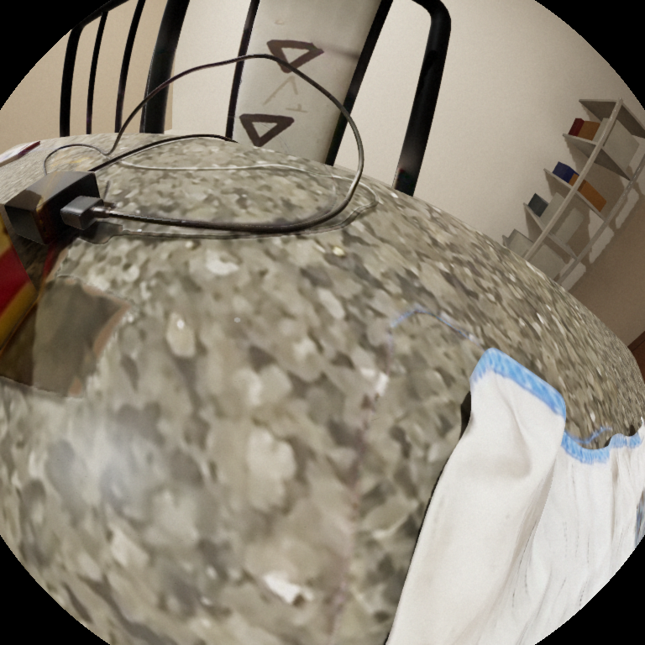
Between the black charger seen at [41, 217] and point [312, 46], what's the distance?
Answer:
29.8 centimetres.
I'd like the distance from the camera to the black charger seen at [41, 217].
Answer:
6.3 centimetres.
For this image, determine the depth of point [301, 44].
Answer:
17.3 centimetres.
